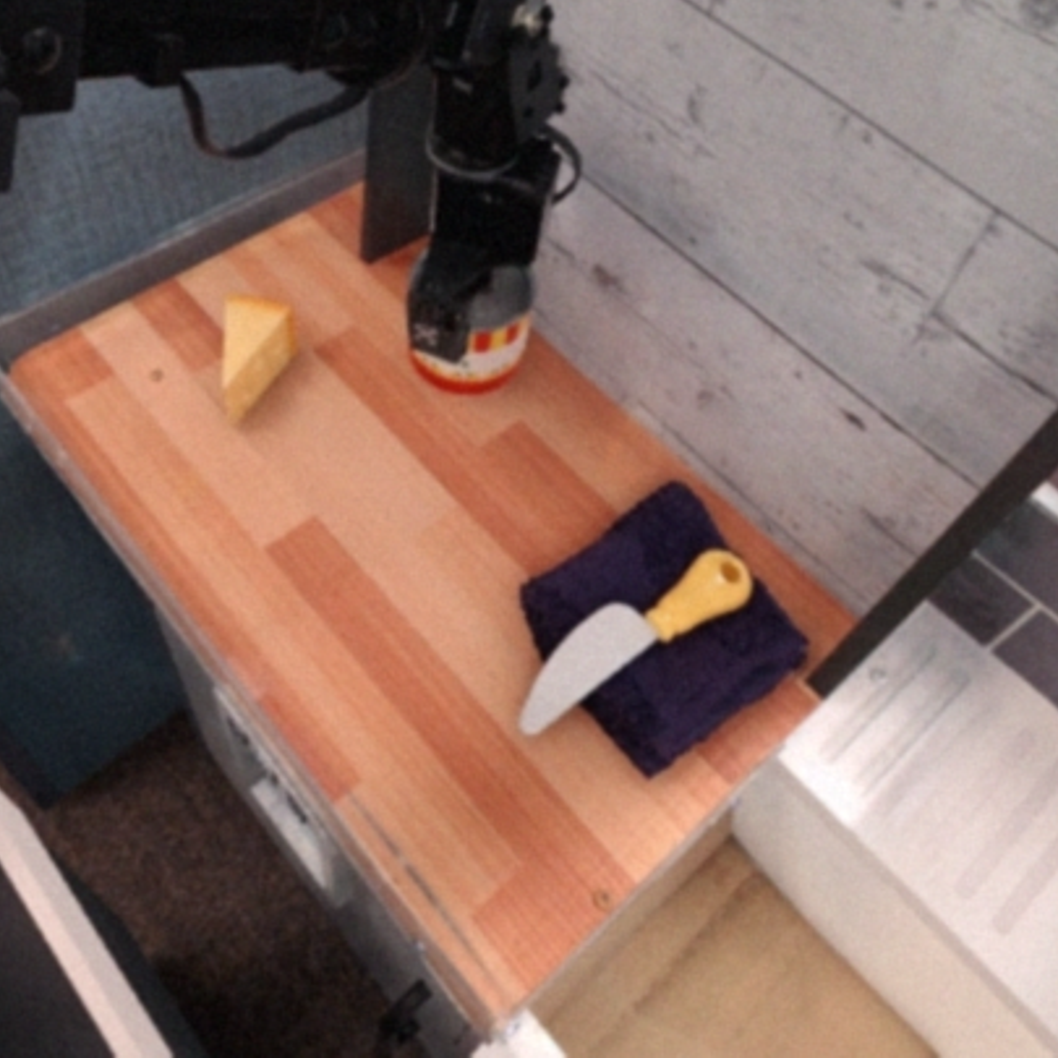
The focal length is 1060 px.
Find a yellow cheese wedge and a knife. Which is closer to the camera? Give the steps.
Yellow cheese wedge: pixel (246, 338), depth: about 52.6 cm
Knife: pixel (701, 594), depth: about 47.4 cm
Compare the depths: 47.4 < 52.6
Closer to the camera: knife
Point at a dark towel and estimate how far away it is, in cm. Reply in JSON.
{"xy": [651, 730], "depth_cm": 45.1}
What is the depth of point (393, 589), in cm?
49.5
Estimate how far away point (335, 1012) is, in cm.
85.8
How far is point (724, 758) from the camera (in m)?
0.462
